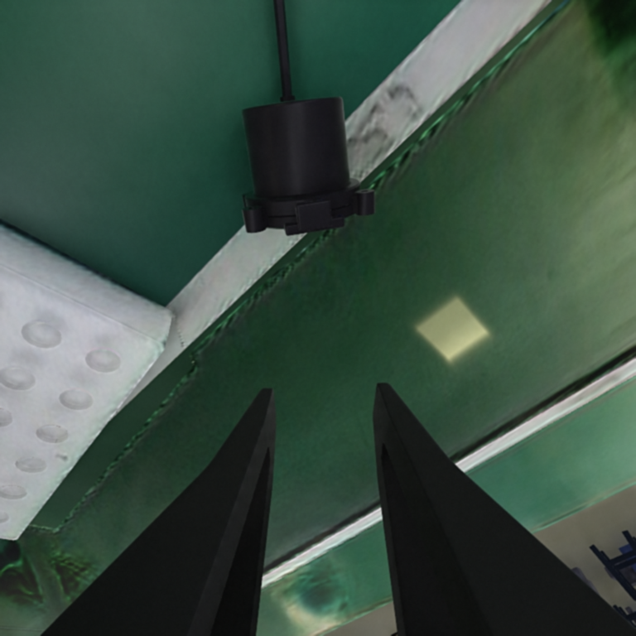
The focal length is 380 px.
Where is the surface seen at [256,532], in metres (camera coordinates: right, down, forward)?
(-0.014, 0.049, 0.086)

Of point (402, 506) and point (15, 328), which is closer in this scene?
point (402, 506)

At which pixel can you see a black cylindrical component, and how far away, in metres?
(317, 197), 0.195 metres

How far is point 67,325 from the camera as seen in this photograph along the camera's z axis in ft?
0.806

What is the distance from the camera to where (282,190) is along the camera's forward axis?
19.9cm

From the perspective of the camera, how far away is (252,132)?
7.64 inches

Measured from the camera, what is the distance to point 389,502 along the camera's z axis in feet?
0.284

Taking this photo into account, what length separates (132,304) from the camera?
0.892 feet

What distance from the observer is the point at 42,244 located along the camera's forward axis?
0.248m

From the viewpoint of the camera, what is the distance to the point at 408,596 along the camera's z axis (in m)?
0.077

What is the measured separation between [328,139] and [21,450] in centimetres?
33.7

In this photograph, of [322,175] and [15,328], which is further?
[15,328]

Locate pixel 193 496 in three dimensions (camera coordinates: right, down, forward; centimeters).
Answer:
(-2.0, 2.9, 6.2)

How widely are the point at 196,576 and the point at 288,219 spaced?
174mm

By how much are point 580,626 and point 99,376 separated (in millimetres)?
301

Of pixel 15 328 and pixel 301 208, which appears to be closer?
pixel 301 208

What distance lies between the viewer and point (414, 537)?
0.083 metres
